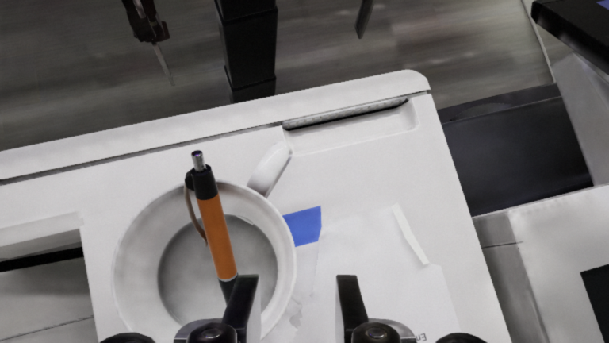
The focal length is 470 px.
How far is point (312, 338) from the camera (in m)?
0.324
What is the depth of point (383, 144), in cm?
36.0
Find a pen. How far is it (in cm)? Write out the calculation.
Location: (217, 232)
Opposite edges: (197, 231), (226, 224)
Apparent span = sqrt((226 - 197)^2 + (231 - 224)^2) = 30 px
Physical span: about 1.7 cm
Depth = focal length * physical span / apparent span = 470 * 1.7 / 30 = 26.6 cm
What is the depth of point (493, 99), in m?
0.657
